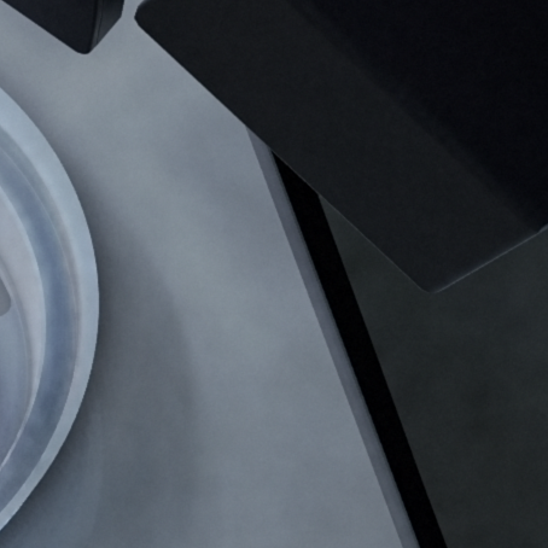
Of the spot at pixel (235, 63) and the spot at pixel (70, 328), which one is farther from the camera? spot at pixel (70, 328)
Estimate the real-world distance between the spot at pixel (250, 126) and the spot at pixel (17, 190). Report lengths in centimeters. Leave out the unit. 21.3
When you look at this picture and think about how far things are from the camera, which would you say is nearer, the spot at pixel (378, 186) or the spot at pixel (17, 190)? spot at pixel (378, 186)
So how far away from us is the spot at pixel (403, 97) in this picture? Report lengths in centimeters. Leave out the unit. 38.2
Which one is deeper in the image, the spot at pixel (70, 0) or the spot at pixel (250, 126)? spot at pixel (70, 0)
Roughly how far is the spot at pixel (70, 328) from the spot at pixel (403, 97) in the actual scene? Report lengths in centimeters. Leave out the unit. 22.3
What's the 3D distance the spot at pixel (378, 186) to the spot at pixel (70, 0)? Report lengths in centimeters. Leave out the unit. 19.1
